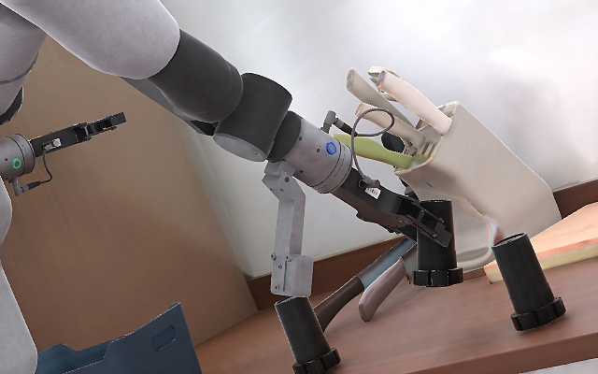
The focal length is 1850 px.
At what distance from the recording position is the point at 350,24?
2647mm

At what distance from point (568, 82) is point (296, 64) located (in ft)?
1.546

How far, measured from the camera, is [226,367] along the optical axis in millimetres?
2485

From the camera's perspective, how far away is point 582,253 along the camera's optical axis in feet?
7.153

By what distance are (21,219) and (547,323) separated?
1.001 m

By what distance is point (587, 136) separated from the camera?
8.014 ft

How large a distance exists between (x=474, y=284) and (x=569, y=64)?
0.326m

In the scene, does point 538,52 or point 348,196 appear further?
point 538,52

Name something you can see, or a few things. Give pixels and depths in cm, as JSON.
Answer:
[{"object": "beige kitchen utensil", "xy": [415, 135], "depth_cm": 236.6}, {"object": "black cylinder", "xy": [512, 256], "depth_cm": 189.3}, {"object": "white handled knife", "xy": [417, 101], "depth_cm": 232.2}, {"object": "silver handled utensil", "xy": [382, 289], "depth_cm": 240.9}, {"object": "green handled knife", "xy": [365, 151], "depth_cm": 231.9}]

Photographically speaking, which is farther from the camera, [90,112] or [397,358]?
[90,112]

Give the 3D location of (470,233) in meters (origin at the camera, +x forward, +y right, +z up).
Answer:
(2.390, 0.221, -0.060)

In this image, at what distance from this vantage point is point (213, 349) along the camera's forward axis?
106.73 inches

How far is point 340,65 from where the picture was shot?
105.66 inches

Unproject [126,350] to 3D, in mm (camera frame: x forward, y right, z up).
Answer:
(2312, -215, -204)

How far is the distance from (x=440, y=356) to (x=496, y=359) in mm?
113

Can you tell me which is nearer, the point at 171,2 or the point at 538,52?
the point at 538,52

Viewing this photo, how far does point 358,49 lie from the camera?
265.2cm

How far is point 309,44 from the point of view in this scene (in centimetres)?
271.0
